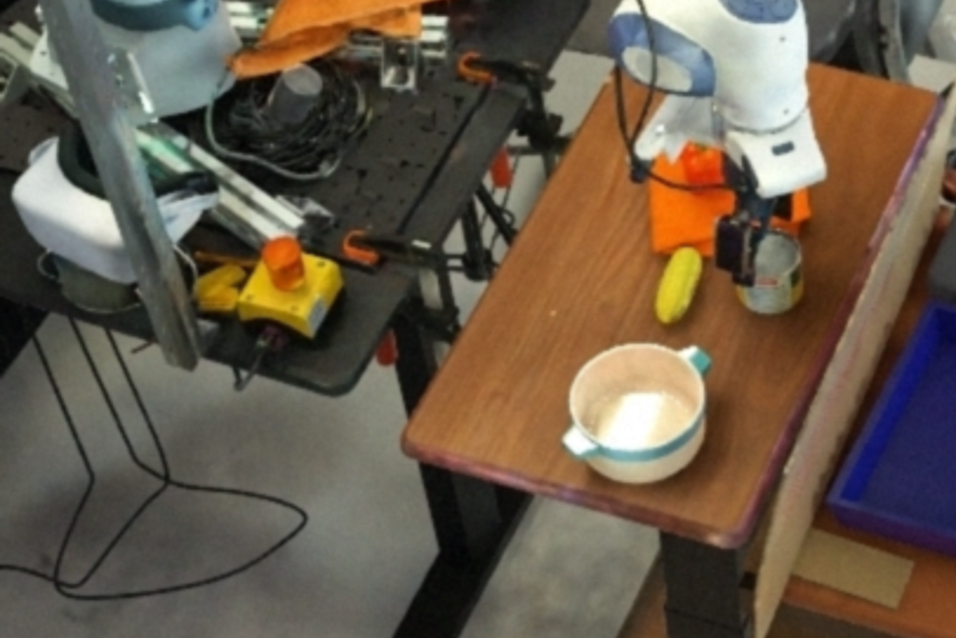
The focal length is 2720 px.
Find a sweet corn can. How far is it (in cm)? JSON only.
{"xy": [766, 293], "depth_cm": 261.3}
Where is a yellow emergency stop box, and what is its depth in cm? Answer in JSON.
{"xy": [283, 302], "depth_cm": 260.8}
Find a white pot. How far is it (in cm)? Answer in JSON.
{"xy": [627, 399], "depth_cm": 256.9}
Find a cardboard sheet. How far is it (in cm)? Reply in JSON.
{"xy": [834, 391], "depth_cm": 254.3}
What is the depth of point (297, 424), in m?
3.51
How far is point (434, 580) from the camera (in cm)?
328.2
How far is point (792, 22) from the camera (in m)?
2.36
